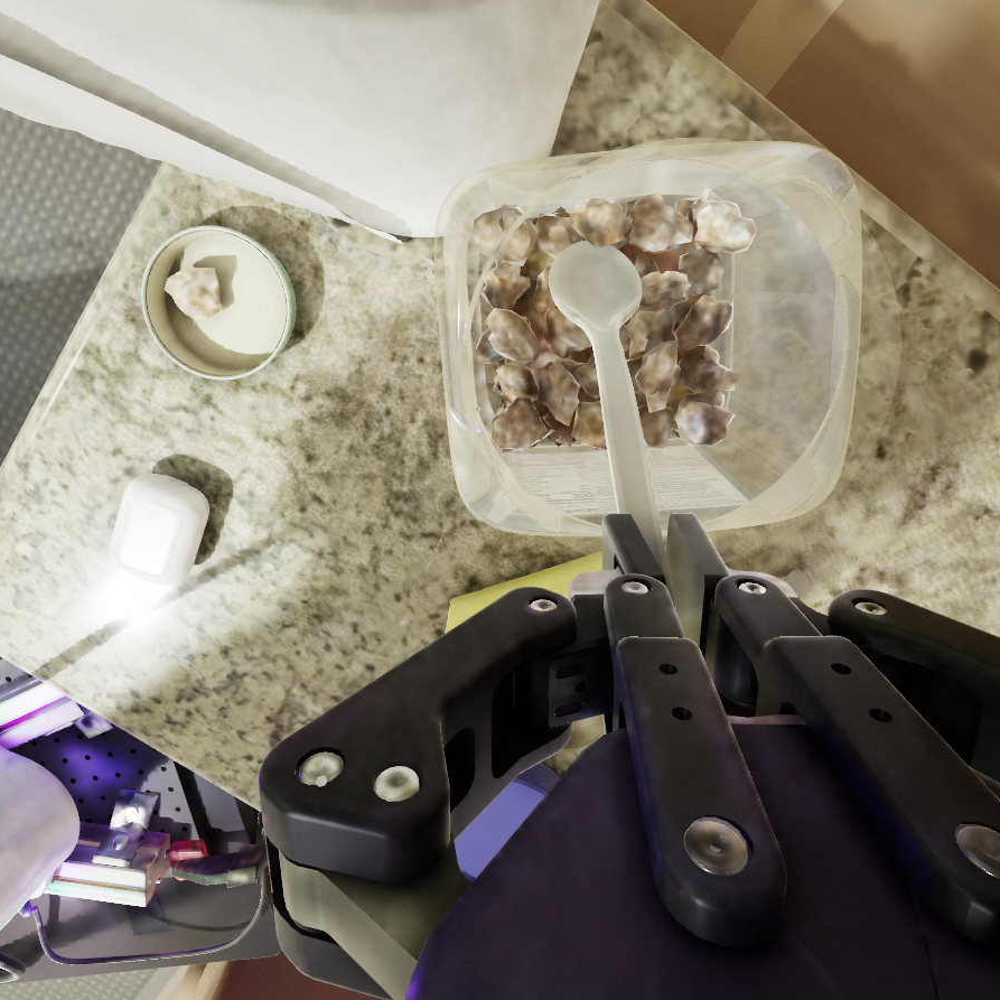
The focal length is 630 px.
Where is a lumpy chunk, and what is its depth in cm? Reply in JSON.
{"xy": [669, 222], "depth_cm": 25.2}
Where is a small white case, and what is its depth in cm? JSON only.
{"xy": [167, 510], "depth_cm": 33.1}
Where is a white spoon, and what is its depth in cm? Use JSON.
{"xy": [609, 277], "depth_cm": 26.1}
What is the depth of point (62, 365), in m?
0.340
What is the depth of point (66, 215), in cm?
126.4
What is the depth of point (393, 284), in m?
0.321
